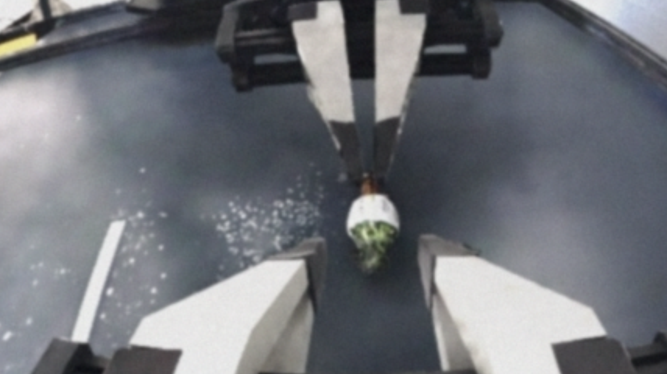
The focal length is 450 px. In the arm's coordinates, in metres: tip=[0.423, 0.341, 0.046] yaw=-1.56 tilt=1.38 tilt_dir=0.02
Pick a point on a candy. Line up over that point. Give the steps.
Candy: pixel (385, 220)
Where the gripper would land: (376, 314)
Offset right in the image ≈ 0.004 m
Offset up in the image ≈ 0.028 m
Image right, in the arm's axes = (cos(yaw), sin(yaw)) = (cos(-1.56), sin(-1.56)) = (0.011, -1.000)
Image up, in the arm's axes = (-sin(yaw), cos(yaw)) = (1.000, 0.011)
Move = offset right × image right + offset up × image up = 0.004 × (0.011, -1.000) + 0.028 × (1.000, 0.011) = (0.028, -0.004) m
New position = tip + move = (0.423, 0.341) + (0.028, -0.004) = (0.451, 0.337) m
Distance to move = √(0.028² + (-0.004)²) = 0.028 m
Lined up to begin with (within 0.02 m)? 0.028 ≥ 0.02, so no
